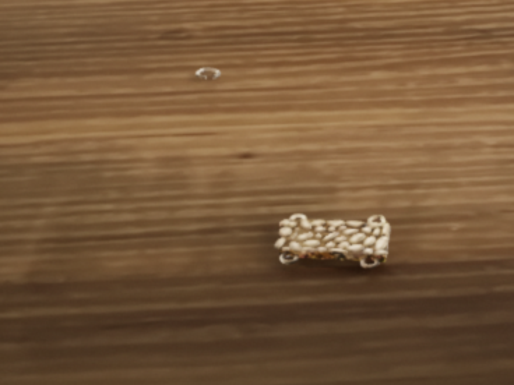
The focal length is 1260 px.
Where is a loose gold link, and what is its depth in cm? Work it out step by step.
Position in the image: (355, 237)
Edges: (278, 240), (387, 242)
Size in the image = √((387 - 278)² + (242 - 240)²) = 109 px
Physical size ≈ 2.8 cm
Distance from the camera = focal length · physical size / size in the image = 1260 · 2.8 / 109 = 32.4 cm
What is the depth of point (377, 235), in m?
0.320
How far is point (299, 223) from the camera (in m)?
0.324
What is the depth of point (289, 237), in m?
0.320
